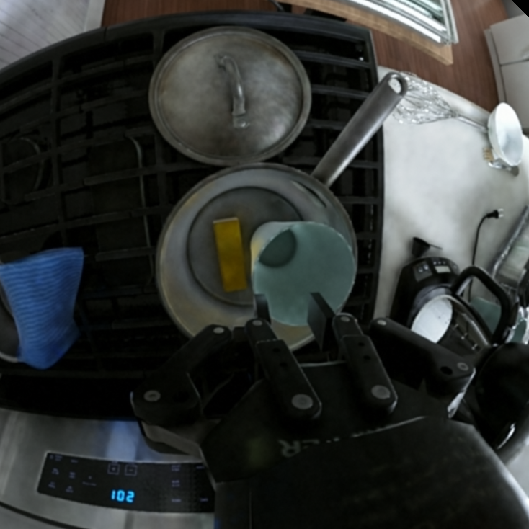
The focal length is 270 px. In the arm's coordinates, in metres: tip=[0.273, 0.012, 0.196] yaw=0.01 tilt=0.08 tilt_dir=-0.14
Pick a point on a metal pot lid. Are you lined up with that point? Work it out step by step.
Metal pot lid: at (230, 80)
Where the gripper would land: (253, 251)
Gap right in the image ~ -0.027 m
Gap up in the image ~ 0.190 m
Image right, in the arm's axes = (cos(yaw), sin(yaw)) = (cos(0.01), sin(0.01)) = (1.000, 0.010)
Image up, in the arm's axes = (-sin(yaw), cos(yaw)) = (-0.010, 1.000)
Move = gap right * image right + gap up * image up = -0.027 * (1.000, 0.010) + 0.190 * (-0.010, 1.000) = (-0.029, 0.190) m
Goal = tip + move = (0.273, 0.012) + (-0.029, 0.190) = (0.244, 0.202) m
Length of the move = sqrt((-0.029)**2 + 0.190**2) = 0.192 m
Lined up (within 0.02 m)? 0.192 >= 0.02, so no
